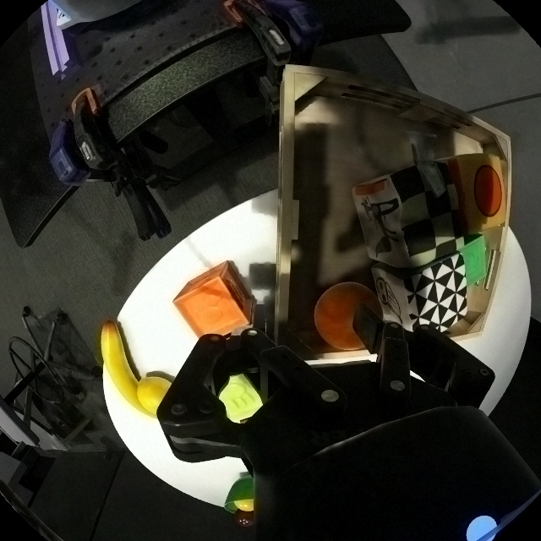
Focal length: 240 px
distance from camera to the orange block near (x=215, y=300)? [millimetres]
Approx. 213 mm
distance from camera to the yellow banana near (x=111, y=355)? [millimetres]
Approx. 250 mm
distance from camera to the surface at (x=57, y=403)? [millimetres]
Approx. 917 mm
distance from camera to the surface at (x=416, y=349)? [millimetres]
Approx. 114 mm
